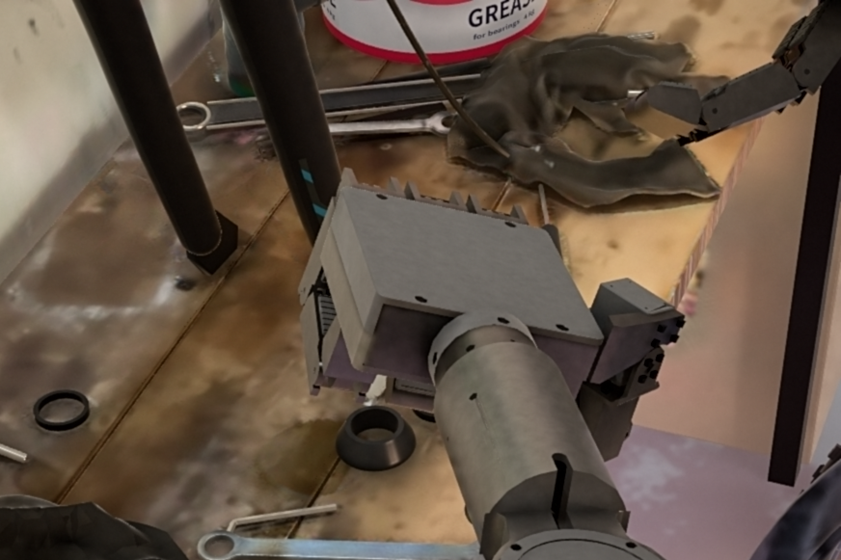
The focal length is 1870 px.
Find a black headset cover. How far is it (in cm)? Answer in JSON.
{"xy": [359, 455], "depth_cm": 110.5}
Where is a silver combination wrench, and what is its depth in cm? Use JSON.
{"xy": [262, 546], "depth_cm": 106.0}
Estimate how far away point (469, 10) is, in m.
1.404
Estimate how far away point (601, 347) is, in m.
0.736
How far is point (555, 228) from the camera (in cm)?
125.0
